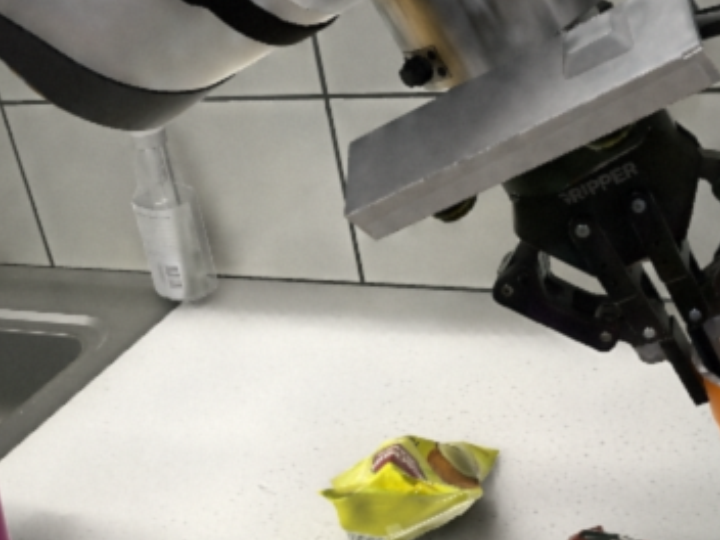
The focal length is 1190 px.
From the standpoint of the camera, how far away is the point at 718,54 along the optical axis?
0.950 meters

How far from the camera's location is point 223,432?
1.012 m

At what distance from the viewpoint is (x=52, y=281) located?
53.51 inches

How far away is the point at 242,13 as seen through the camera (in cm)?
36.2

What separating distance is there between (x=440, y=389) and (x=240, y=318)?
27.4 centimetres

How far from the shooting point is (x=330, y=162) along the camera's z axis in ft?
3.824

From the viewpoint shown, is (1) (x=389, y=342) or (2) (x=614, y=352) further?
(1) (x=389, y=342)

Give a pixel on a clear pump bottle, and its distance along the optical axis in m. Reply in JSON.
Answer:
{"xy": [162, 181], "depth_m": 1.196}

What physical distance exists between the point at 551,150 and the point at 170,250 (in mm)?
872

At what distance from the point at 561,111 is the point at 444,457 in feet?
1.678

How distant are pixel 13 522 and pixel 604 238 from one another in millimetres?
632

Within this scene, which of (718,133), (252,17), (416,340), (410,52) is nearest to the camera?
(252,17)

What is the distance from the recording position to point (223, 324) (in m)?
1.196

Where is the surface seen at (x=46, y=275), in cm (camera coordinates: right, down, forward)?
(-36.0, 0.6, 139.0)

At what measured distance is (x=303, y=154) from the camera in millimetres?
1175

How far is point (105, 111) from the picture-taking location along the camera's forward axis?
0.400m

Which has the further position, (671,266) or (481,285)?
(481,285)

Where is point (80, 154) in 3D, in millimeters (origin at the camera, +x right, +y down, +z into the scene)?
(-300, -124, 1303)

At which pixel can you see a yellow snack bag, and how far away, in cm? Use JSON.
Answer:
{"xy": [438, 479], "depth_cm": 82.1}
